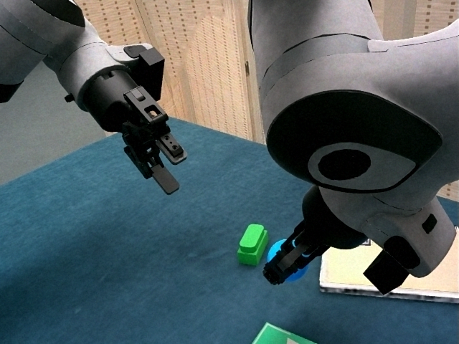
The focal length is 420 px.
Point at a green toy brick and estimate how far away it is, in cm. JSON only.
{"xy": [248, 245], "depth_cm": 67.6}
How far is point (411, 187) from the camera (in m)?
0.32
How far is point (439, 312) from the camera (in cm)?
56.2
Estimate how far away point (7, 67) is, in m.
0.51
